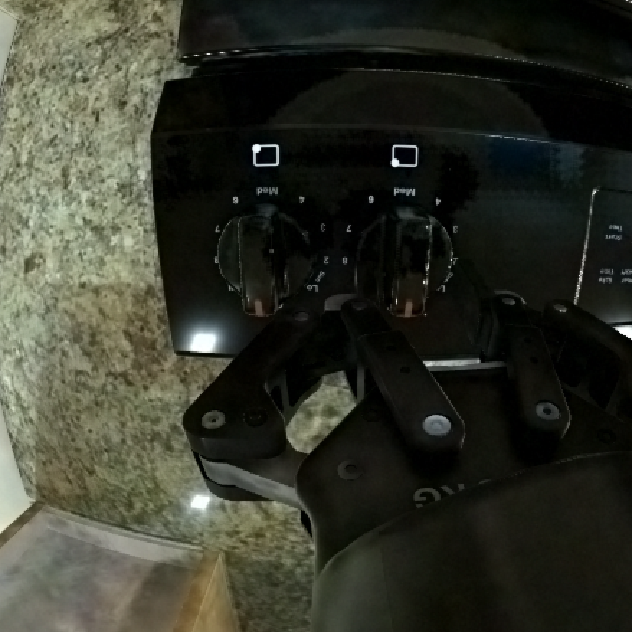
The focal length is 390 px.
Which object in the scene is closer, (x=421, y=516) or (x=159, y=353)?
(x=421, y=516)

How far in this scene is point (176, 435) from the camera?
33.6cm

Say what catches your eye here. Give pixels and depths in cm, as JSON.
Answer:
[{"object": "stove knob", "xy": [392, 231], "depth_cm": 17.8}]

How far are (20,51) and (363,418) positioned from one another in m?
0.513

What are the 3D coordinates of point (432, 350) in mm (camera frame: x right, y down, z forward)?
(71, 22, 232)

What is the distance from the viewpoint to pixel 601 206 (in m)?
0.186

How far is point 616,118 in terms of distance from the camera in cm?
17.3

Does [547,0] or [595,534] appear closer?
[595,534]

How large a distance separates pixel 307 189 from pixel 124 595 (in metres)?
0.423

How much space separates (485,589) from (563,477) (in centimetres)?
1.7

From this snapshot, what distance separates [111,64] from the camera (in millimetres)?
281

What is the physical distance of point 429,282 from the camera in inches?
7.82

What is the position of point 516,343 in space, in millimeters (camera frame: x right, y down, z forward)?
(53, 8, 94)

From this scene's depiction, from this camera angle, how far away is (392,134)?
18.2 centimetres

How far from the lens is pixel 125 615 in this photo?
277mm

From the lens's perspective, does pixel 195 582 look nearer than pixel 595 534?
No

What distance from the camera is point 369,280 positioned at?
0.145m
